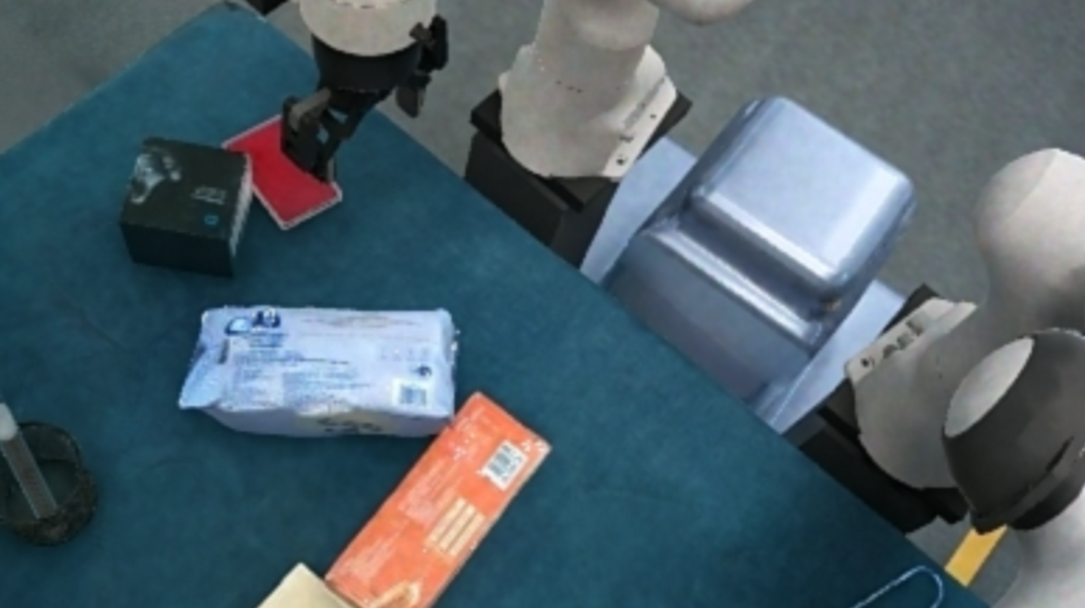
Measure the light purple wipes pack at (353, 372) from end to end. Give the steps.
Real size ≈ 24.0 cm
Endpoints: (191, 369), (454, 374)
Size in pixels = sqrt((454 - 191)^2 + (374 - 369)^2) = 263 px
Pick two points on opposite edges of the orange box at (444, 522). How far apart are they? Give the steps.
Real size ≈ 8.9 cm
Endpoints: (398, 487), (476, 546)
Size in pixels = sqrt((476 - 398)^2 + (546 - 487)^2) = 98 px
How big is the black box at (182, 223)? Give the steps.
Real size ≈ 12.9 cm
Endpoints: (175, 268), (196, 143)
Size in pixels = sqrt((196 - 175)^2 + (268 - 143)^2) = 127 px
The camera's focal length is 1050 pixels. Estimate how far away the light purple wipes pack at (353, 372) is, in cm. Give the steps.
Distance from the camera = focal length * real size / size in pixels = 1050 * 24.0 / 263 = 95.8 cm
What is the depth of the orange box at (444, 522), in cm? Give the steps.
Distance from the camera = focal length * real size / size in pixels = 1050 * 8.9 / 98 = 95.4 cm
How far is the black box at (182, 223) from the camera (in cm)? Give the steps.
Distance from the camera = focal length * real size / size in pixels = 1050 * 12.9 / 127 = 106.7 cm
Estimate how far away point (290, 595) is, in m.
0.950
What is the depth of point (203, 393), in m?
0.951
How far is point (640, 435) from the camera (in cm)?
107.3
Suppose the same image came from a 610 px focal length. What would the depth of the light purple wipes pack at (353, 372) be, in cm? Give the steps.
Distance from the camera = focal length * real size / size in pixels = 610 * 24.0 / 263 = 55.7 cm
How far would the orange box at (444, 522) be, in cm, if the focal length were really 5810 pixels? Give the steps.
Distance from the camera = focal length * real size / size in pixels = 5810 * 8.9 / 98 = 527.6 cm
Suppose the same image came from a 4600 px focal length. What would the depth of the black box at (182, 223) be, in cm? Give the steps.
Distance from the camera = focal length * real size / size in pixels = 4600 * 12.9 / 127 = 467.2 cm
